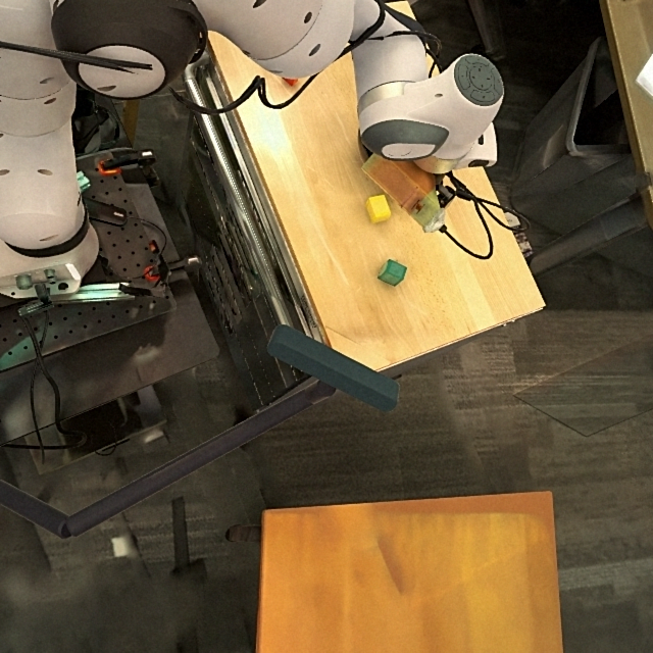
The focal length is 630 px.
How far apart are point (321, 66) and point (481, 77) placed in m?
0.237

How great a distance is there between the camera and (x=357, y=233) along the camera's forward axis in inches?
45.65

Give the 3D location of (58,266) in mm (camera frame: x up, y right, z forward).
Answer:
(96, -431, 1016)

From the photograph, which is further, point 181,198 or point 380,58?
point 181,198

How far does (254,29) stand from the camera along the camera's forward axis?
559 mm

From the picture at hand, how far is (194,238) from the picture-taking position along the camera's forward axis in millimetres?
1726

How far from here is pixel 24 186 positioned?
0.725m

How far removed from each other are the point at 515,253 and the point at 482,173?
17.7cm

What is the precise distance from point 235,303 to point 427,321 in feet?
1.817

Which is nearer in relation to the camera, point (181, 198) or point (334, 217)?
point (334, 217)

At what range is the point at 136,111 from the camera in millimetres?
1507

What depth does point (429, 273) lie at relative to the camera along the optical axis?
118.2 cm

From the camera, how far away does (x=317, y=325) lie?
111.0cm

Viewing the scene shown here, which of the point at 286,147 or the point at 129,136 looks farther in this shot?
the point at 129,136

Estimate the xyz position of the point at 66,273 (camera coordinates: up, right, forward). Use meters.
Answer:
(0.088, -0.434, 1.056)

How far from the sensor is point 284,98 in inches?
46.75
